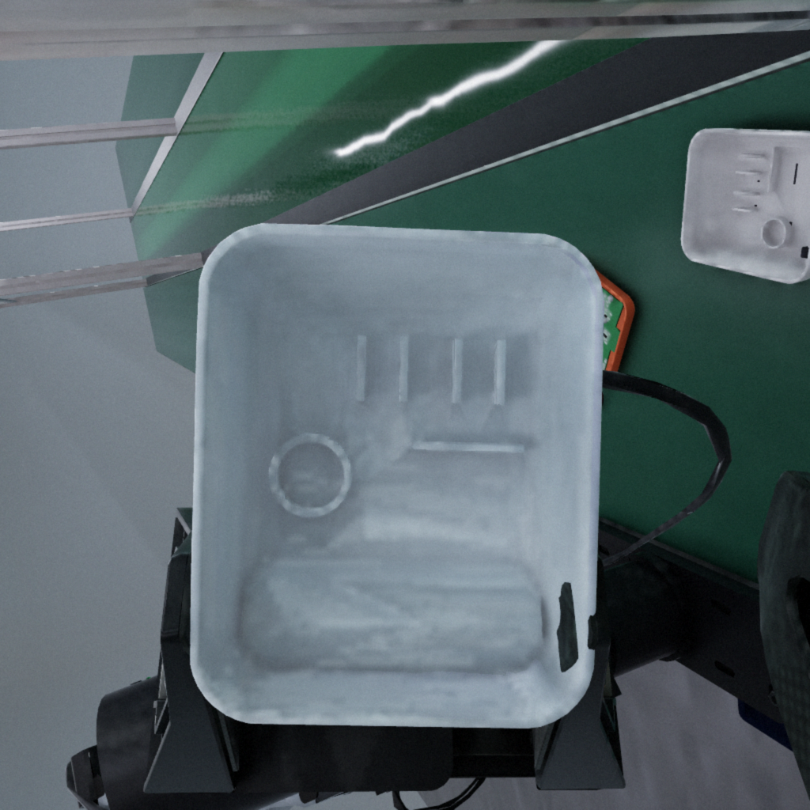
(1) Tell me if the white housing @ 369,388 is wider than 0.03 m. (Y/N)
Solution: Y
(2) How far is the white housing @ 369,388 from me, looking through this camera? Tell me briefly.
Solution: Depth: 0.144 m.
